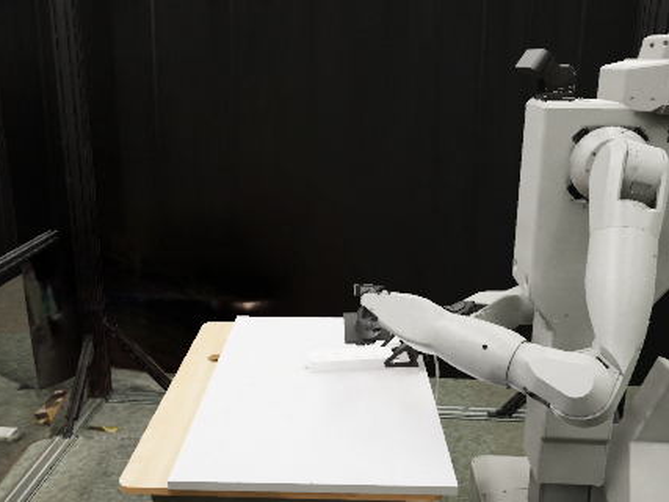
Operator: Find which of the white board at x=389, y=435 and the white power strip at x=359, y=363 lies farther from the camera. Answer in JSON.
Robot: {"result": "white power strip"}
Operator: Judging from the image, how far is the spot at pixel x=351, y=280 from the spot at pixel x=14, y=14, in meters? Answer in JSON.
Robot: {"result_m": 1.69}
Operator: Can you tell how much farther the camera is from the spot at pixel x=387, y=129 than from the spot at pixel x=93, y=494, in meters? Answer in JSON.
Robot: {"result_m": 0.66}
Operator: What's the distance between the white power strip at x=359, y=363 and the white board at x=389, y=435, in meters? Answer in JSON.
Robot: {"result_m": 0.29}
